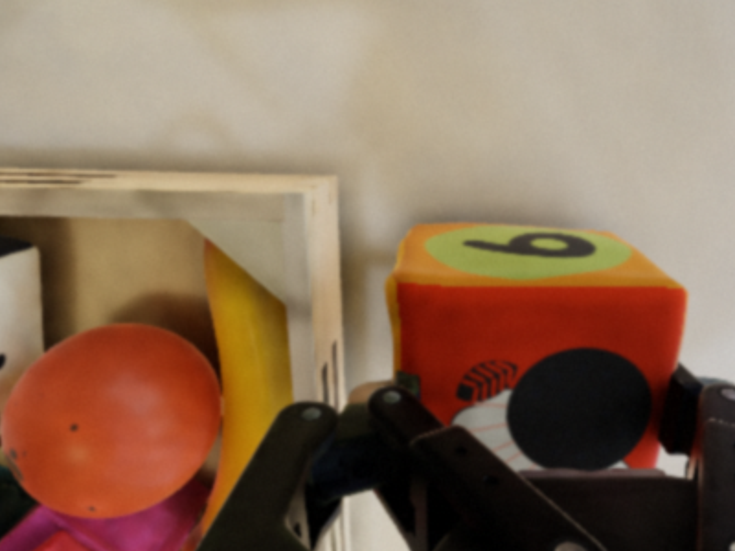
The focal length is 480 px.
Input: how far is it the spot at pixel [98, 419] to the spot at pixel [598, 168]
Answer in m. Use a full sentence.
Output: The distance separating the spot at pixel [98, 419] and the spot at pixel [598, 168] is roughly 0.202 meters.
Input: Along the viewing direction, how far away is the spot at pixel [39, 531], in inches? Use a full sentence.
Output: Relative to the camera, the spot at pixel [39, 531] sits at a depth of 7.9 inches.
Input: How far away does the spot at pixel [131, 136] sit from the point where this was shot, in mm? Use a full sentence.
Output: The distance from the camera to the spot at pixel [131, 136] is 208 millimeters.
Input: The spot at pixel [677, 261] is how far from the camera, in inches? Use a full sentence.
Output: The spot at pixel [677, 261] is at a depth of 7.7 inches.
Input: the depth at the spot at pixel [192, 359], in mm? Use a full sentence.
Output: The spot at pixel [192, 359] lies at roughly 196 millimeters from the camera.
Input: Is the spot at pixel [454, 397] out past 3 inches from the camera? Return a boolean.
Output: true
